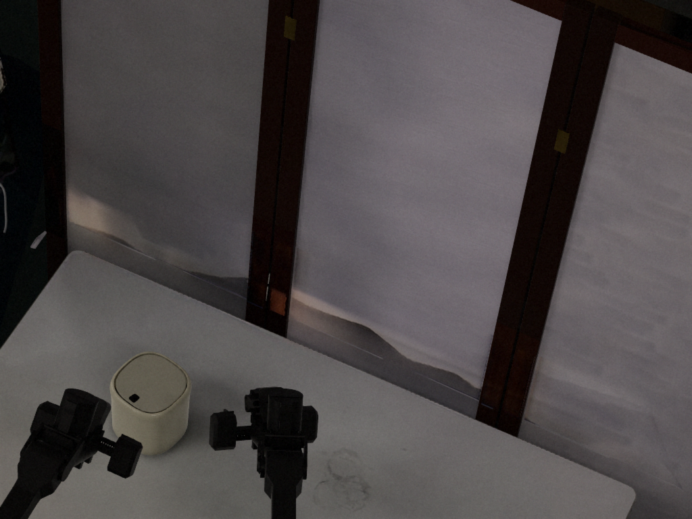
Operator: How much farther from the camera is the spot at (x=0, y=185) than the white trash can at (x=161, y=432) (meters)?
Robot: about 0.77 m
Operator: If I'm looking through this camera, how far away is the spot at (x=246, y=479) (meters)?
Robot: about 4.14 m
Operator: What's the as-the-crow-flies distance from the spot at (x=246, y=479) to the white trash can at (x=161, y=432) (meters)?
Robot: about 0.18 m
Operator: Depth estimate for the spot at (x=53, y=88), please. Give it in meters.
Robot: about 4.28 m
